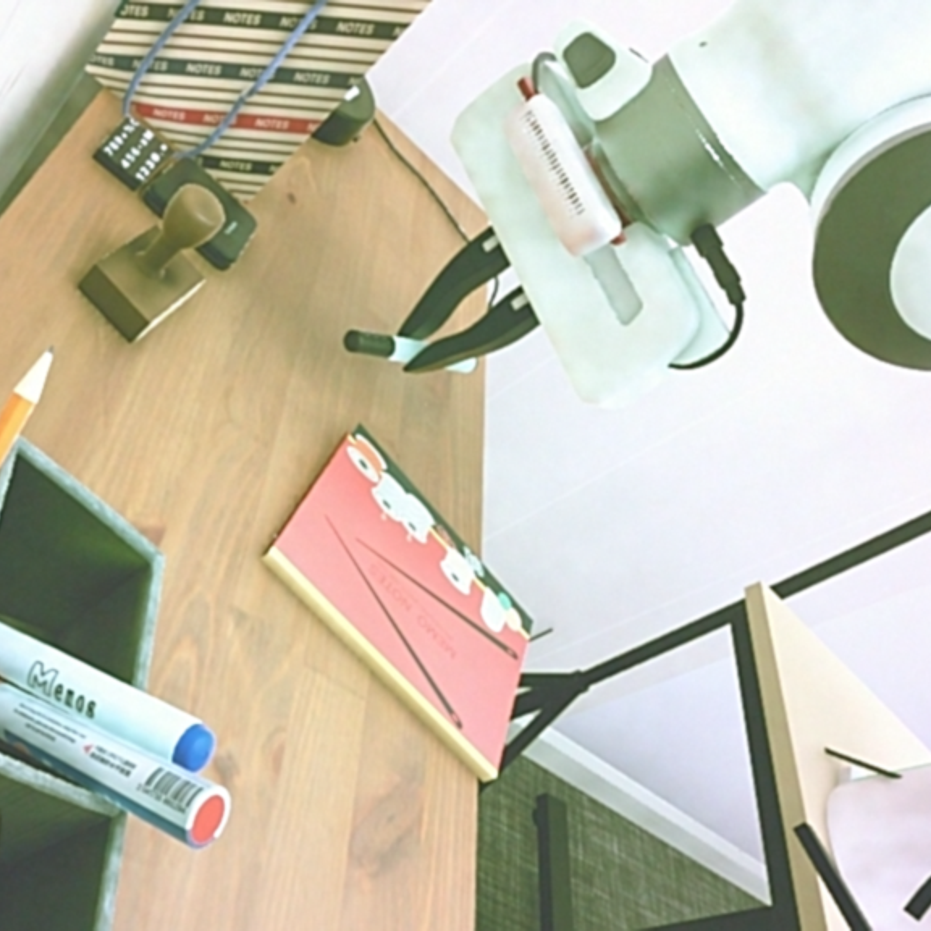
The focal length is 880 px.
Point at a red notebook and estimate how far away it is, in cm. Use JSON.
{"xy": [421, 650], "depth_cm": 49.0}
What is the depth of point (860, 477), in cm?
116.5
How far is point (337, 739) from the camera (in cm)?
42.9
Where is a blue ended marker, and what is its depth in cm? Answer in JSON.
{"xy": [57, 676], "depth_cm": 27.1}
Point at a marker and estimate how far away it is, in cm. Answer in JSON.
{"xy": [52, 729], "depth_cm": 26.2}
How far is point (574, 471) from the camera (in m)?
1.220
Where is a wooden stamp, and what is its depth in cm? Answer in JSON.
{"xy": [123, 285], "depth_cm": 44.8}
